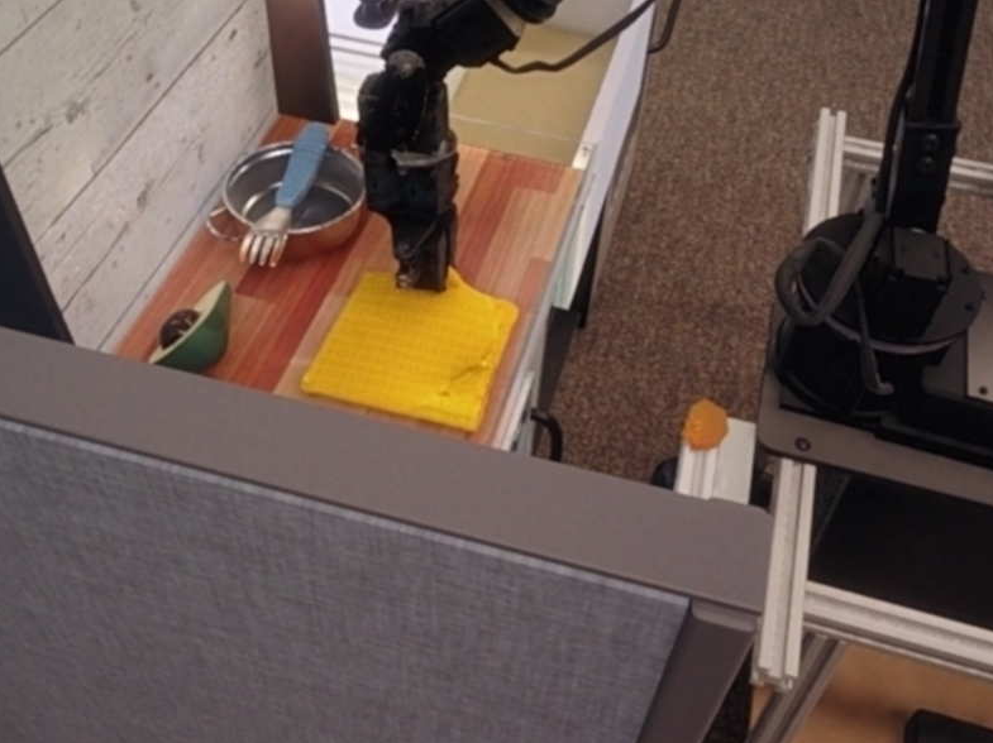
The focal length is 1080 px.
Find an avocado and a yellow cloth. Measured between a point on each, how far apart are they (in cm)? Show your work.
Avocado: at (199, 329), depth ≈ 62.1 cm
Yellow cloth: at (442, 354), depth ≈ 66.0 cm
Difference in the image plane ≈ 14.0 cm
Depth difference = 66.0 - 62.1 = 3.9 cm
Straight-line distance = √(difference in the image plane² + depth difference²) = √(14.0² + 3.9²) = 14.5 cm
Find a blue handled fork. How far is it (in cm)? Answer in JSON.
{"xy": [289, 196], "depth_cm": 71.7}
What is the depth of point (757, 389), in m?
1.328
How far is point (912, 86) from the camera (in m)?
0.517
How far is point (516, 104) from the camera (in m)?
1.018
